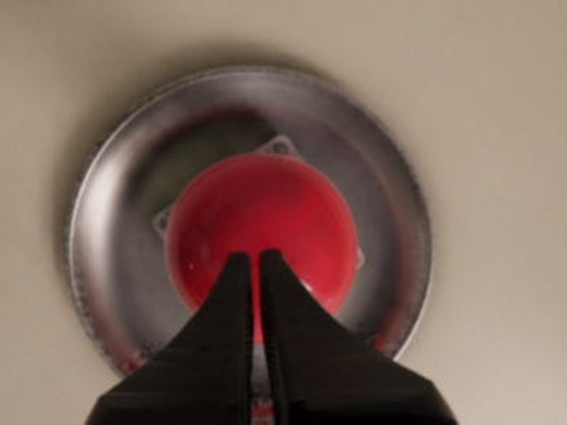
[INFO] EE-frame vertical error the point at (191, 194) (inches; positive means down): -0.2
[INFO] the point at (191, 194) sideways correction (inches; positive means right): -1.0
[INFO] sideways offset of the point at (532, 155) from fingertips (inches; use signs: + is right): +6.4
